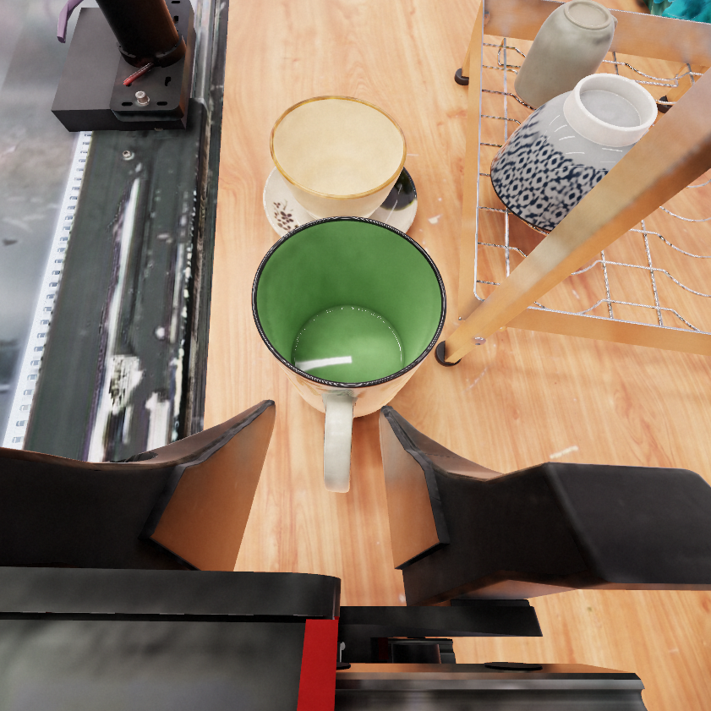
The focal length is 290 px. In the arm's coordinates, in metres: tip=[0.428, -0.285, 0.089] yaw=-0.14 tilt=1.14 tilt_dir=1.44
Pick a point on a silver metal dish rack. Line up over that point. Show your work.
Silver metal dish rack: pixel (708, 99)
Spot straight below the gripper: (329, 402)
Gap right in the picture ~ 0.095 m
Gap up in the picture ~ 0.061 m
Picture right, in the arm's axes = (cos(yaw), sin(yaw)) = (cos(-0.14), sin(-0.14)) = (0.990, -0.140)
Picture up, in the arm's axes = (-sin(yaw), cos(yaw)) = (0.140, 0.990)
Move = gap right * picture right + gap up * picture up = 0.095 * (0.990, -0.140) + 0.061 * (0.140, 0.990) = (0.103, 0.047) m
Target = tip + move = (0.428, -0.285) + (0.103, 0.047) = (0.531, -0.238) m
Distance to move = sqrt(0.103**2 + 0.047**2) = 0.113 m
Lined up already (within 0.02 m)? 0.113 >= 0.02, so no
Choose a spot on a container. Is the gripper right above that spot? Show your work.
Container: pixel (363, 307)
Spot straight below the gripper: (329, 402)
Gap right in the picture ~ 0.020 m
Gap up in the picture ~ 0.102 m
Picture right, in the arm's axes = (cos(yaw), sin(yaw)) = (cos(-0.14), sin(-0.14)) = (0.990, -0.140)
Picture up, in the arm's axes = (-sin(yaw), cos(yaw)) = (0.140, 0.990)
Move = gap right * picture right + gap up * picture up = 0.020 * (0.990, -0.140) + 0.102 * (0.140, 0.990) = (0.034, 0.098) m
Target = tip + move = (0.428, -0.285) + (0.034, 0.098) = (0.462, -0.187) m
Distance to move = sqrt(0.034**2 + 0.098**2) = 0.104 m
Lined up (within 0.02 m)? 0.104 >= 0.02, so no
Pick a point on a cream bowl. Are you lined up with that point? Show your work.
Cream bowl: pixel (357, 172)
Spot straight below the gripper: (329, 402)
Gap right in the picture ~ 0.010 m
Gap up in the picture ~ 0.248 m
Picture right, in the arm's axes = (cos(yaw), sin(yaw)) = (cos(-0.14), sin(-0.14)) = (0.990, -0.140)
Picture up, in the arm's axes = (-sin(yaw), cos(yaw)) = (0.140, 0.990)
Move = gap right * picture right + gap up * picture up = 0.010 * (0.990, -0.140) + 0.248 * (0.140, 0.990) = (0.045, 0.244) m
Target = tip + move = (0.428, -0.285) + (0.045, 0.244) = (0.473, -0.041) m
Distance to move = sqrt(0.045**2 + 0.244**2) = 0.248 m
Lined up (within 0.02 m)? 0.248 >= 0.02, so no
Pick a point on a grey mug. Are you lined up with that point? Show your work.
Grey mug: pixel (560, 61)
Spot straight below the gripper: (329, 402)
Gap right in the picture ~ 0.181 m
Gap up in the picture ~ 0.306 m
Picture right, in the arm's axes = (cos(yaw), sin(yaw)) = (cos(-0.14), sin(-0.14)) = (0.990, -0.140)
Picture up, in the arm's axes = (-sin(yaw), cos(yaw)) = (0.140, 0.990)
Move = gap right * picture right + gap up * picture up = 0.181 * (0.990, -0.140) + 0.306 * (0.140, 0.990) = (0.222, 0.278) m
Target = tip + move = (0.428, -0.285) + (0.222, 0.278) = (0.650, -0.007) m
Distance to move = sqrt(0.222**2 + 0.278**2) = 0.356 m
Lined up (within 0.02 m)? 0.356 >= 0.02, so no
